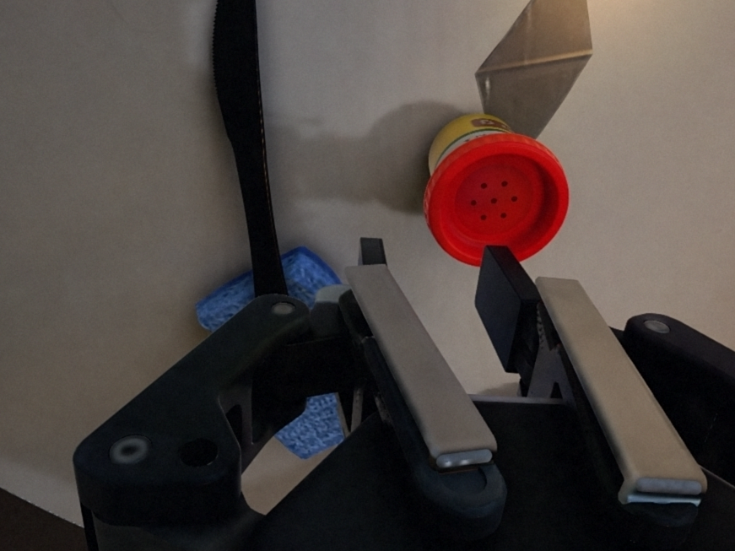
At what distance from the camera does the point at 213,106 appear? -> Maybe 23.5 cm.
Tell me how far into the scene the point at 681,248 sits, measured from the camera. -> The camera is 28.0 cm from the point at 681,248.
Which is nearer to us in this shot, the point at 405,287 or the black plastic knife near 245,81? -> Pretty sure it's the black plastic knife near 245,81.
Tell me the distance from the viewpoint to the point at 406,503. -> About 7.8 cm.
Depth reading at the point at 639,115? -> Estimated at 24.4 cm.
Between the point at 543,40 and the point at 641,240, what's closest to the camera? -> The closer one is the point at 543,40.
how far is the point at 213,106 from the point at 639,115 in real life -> Straight line: 18.4 cm.
